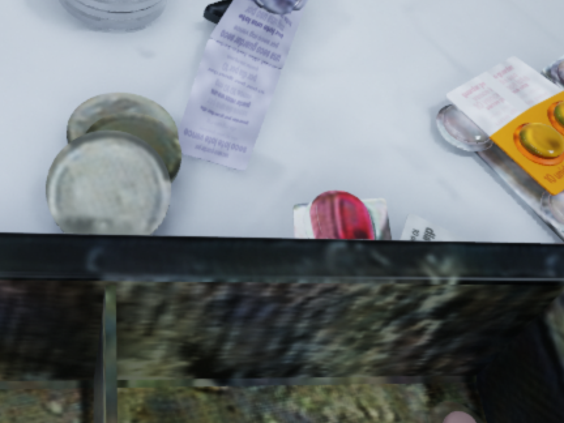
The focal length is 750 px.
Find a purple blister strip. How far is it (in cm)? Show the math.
Pixel: (225, 111)
Edge pixels: (208, 40), (281, 68)
Span in the image = √((281 − 208)² + (68 − 40)²) = 78 px
Actual span ≈ 1.8 cm
Distance = focal length × actual span / span in the image = 750 × 1.8 / 78 = 17.3 cm
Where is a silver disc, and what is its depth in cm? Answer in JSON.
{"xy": [94, 11], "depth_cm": 17.1}
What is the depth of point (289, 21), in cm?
17.8
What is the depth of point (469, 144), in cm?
17.0
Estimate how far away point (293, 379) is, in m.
0.131
